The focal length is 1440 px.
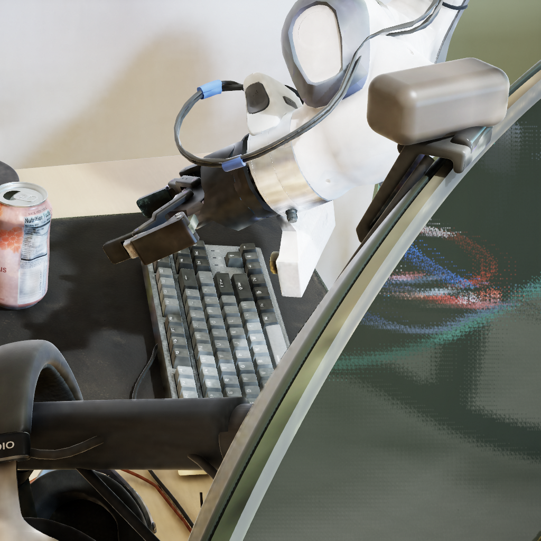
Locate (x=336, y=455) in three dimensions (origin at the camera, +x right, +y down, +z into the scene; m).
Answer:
(0.028, 0.078, 0.605)

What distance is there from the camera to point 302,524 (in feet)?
1.86

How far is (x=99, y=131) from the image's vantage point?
2.14 metres

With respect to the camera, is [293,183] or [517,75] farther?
[517,75]

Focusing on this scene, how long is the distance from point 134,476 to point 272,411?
2.656ft

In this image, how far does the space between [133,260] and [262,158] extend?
14.54 inches

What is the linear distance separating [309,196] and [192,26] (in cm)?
88.7

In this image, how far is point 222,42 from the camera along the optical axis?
2.13 m

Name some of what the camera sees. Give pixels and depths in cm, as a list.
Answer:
- red mouse cable (157, 487): 128.6 cm

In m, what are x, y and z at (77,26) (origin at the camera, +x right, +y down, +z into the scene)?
(-0.272, -0.345, 2.033)

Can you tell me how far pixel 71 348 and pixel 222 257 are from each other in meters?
0.22

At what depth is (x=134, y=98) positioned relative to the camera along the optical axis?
2.13 m

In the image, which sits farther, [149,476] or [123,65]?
[123,65]

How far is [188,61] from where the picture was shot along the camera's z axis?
2125 mm

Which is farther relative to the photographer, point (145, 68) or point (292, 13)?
point (145, 68)

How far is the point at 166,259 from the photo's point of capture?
1535 mm

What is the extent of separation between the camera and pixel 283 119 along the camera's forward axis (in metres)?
1.27

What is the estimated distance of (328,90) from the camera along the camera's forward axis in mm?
1232
